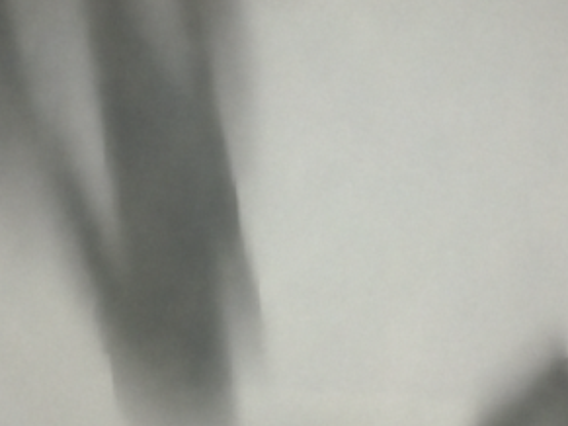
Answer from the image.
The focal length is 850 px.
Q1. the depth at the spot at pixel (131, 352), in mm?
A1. about 231 millimeters

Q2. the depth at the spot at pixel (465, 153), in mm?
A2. about 233 millimeters

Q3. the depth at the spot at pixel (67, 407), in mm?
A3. about 230 millimeters

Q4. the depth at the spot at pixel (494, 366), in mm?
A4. about 232 millimeters

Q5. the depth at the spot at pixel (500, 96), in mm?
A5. about 234 millimeters

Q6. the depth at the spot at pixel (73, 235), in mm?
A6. about 231 millimeters

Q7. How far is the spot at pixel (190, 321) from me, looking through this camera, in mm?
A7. about 231 millimeters

